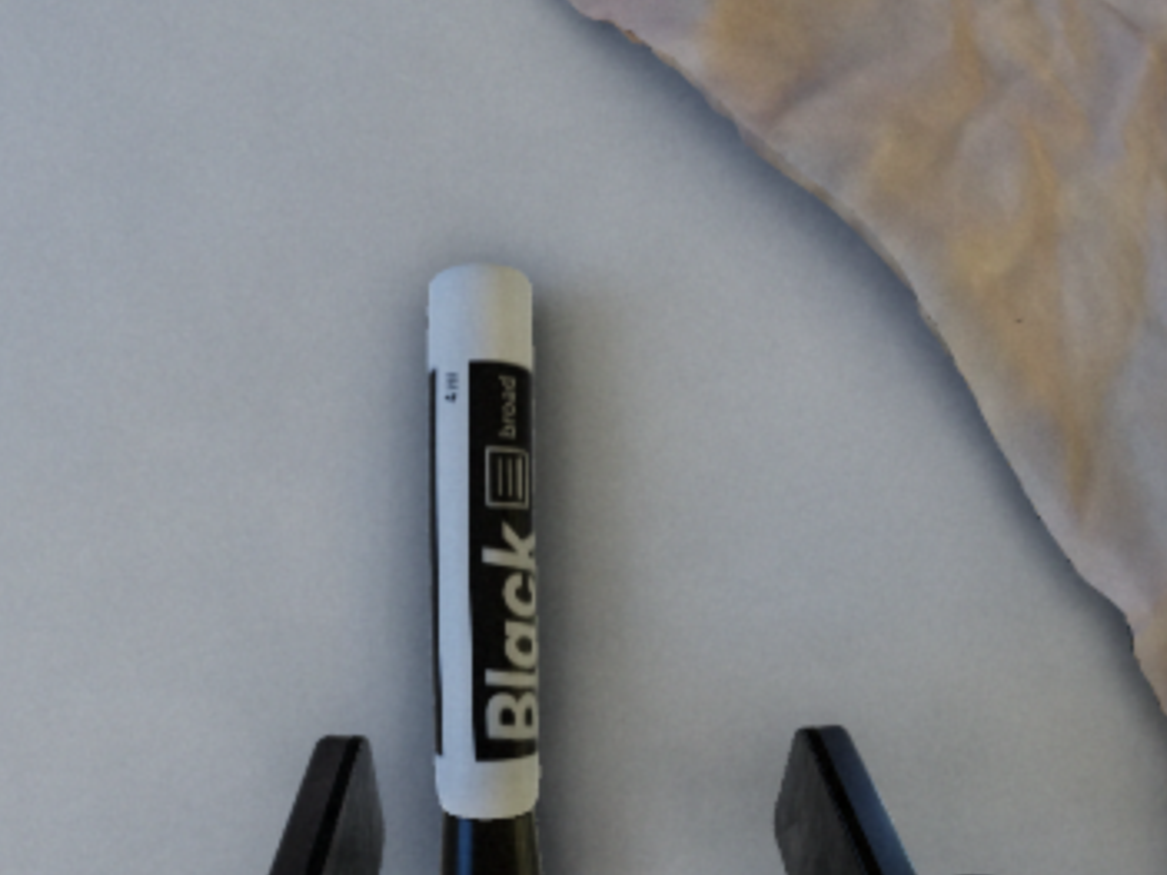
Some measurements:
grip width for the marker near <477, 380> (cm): 1.7
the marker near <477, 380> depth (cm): 12.1
